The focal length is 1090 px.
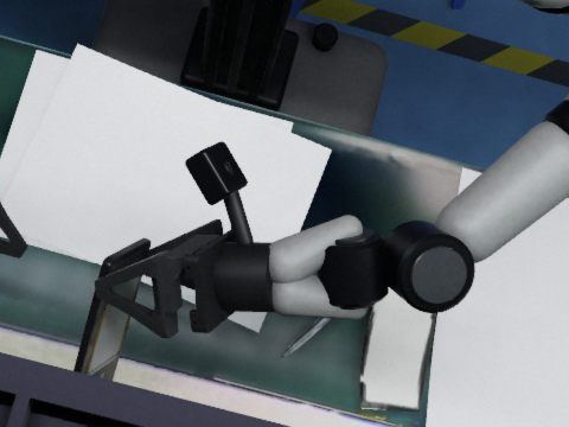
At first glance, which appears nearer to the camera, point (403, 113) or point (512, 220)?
point (512, 220)

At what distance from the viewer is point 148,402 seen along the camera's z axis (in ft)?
1.726

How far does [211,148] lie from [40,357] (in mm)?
353

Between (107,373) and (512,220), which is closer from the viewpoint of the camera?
(512,220)

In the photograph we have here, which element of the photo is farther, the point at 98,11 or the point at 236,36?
the point at 98,11

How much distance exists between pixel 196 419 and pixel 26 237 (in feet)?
2.066

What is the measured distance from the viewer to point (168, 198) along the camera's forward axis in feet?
3.723

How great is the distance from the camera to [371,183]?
45.98 inches

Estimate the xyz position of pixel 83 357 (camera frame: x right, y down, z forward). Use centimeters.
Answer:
(-16.9, 12.1, 91.3)

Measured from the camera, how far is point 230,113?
116.1 cm

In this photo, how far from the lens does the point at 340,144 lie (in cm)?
117.3

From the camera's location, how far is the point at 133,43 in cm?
172.4

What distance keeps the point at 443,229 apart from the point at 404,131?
44.09 inches

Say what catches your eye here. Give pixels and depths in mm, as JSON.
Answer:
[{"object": "paper sheet", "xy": [34, 104], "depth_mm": 1141}]

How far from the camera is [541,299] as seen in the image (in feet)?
3.813

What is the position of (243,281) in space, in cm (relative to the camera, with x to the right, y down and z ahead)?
(-3.2, 5.4, 85.8)

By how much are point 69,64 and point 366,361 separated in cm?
44.3

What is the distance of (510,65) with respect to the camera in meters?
2.011
